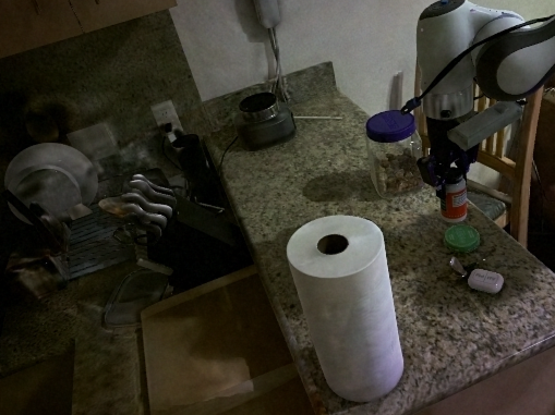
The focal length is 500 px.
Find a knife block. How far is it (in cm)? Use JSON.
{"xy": [196, 231], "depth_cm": 115.3}
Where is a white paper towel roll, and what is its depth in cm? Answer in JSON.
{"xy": [369, 365], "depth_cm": 73.7}
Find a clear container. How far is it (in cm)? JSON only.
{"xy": [387, 179], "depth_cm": 116.7}
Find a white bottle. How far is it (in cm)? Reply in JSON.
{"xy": [457, 205], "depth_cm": 96.7}
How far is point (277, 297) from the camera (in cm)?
101.3
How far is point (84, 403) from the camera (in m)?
1.034
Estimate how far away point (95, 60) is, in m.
1.449
